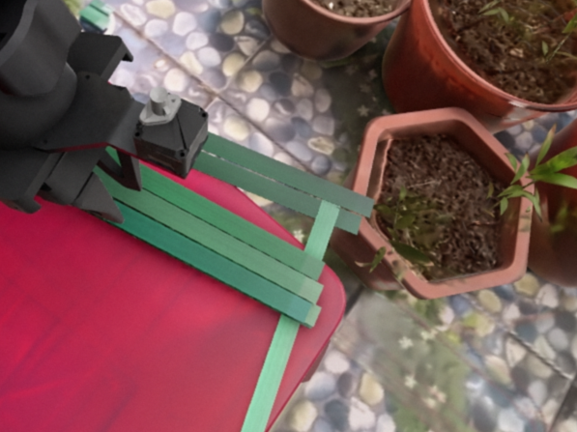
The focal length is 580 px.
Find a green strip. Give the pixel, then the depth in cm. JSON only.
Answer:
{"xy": [212, 263], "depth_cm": 41.7}

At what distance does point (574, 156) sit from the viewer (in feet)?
2.219

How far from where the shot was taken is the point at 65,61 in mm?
265

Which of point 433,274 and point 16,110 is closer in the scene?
point 16,110

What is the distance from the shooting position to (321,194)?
0.468 m

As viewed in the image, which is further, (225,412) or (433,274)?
(433,274)

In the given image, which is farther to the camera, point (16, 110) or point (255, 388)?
point (255, 388)

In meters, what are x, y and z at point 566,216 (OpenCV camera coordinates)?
(0.431, 0.002, 0.931)

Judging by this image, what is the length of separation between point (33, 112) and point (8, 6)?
1.83 inches

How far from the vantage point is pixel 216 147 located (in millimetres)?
455

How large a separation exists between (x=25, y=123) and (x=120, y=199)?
0.149 meters

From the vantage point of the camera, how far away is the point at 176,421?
394 mm

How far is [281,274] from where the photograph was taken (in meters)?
0.430

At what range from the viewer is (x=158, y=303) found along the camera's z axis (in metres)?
0.412

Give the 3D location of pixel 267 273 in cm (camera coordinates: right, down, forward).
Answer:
(-1.6, 4.2, 42.7)

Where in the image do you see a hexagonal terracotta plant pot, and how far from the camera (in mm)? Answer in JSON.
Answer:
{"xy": [456, 179], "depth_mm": 919}

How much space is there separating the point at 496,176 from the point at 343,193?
0.537m

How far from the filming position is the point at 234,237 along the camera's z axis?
430 mm

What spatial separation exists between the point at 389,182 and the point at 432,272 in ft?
0.481
